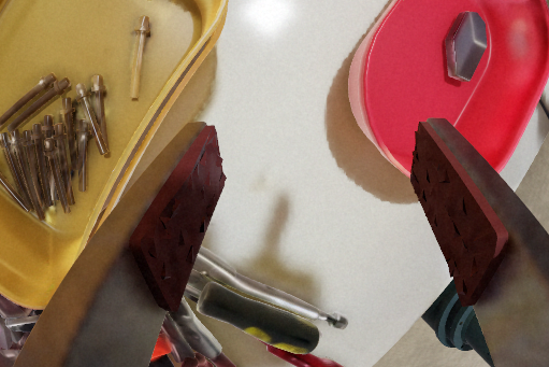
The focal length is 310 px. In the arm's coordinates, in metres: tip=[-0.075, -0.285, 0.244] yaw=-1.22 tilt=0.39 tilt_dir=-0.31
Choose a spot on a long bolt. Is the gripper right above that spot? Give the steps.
Long bolt: at (51, 95)
Spot straight below the gripper: (264, 115)
Gap right in the image ~ -0.135 m
Gap up in the image ~ 0.026 m
Image right, in the arm's axes = (cos(yaw), sin(yaw)) = (cos(-1.22), sin(-1.22)) = (0.344, -0.939)
Image up, in the arm's axes = (-sin(yaw), cos(yaw)) = (0.939, 0.344)
Move = gap right * image right + gap up * image up = -0.135 * (0.344, -0.939) + 0.026 * (0.939, 0.344) = (-0.022, 0.136) m
New position = tip + move = (-0.075, -0.285) + (-0.022, 0.136) = (-0.097, -0.149) m
Length of the move = sqrt((-0.022)**2 + 0.136**2) = 0.138 m
Lined up (within 0.02 m)? 0.138 >= 0.02, so no
